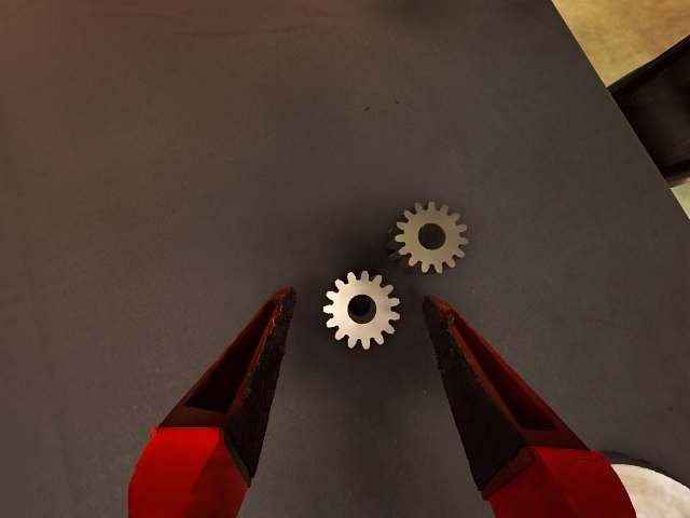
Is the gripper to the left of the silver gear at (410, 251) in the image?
Yes.
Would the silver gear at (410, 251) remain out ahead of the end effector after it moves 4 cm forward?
No.
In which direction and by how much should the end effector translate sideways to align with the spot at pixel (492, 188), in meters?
Right: 0.095 m.
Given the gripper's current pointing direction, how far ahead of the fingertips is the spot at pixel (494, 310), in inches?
Approximately 0.9 in.
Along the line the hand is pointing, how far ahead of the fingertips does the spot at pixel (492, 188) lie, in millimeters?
Approximately 73 mm.
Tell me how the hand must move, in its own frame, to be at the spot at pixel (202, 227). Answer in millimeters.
Left: 110 mm, up: 20 mm, forward: 52 mm.
